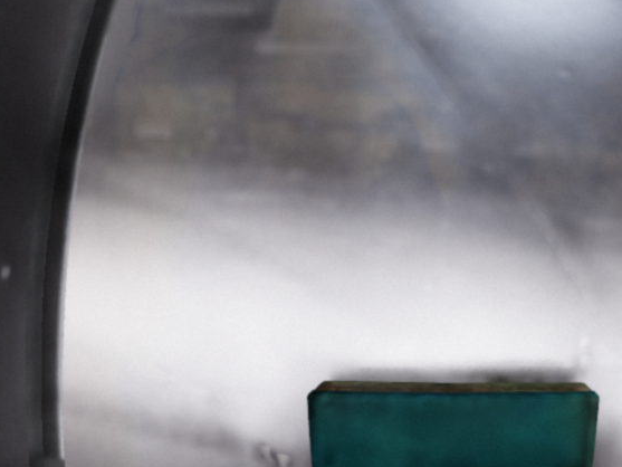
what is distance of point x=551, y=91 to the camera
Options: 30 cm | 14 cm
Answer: 14 cm
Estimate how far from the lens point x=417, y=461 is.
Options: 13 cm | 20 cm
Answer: 13 cm
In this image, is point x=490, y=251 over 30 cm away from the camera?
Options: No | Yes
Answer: No
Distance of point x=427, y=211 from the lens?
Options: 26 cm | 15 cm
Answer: 15 cm
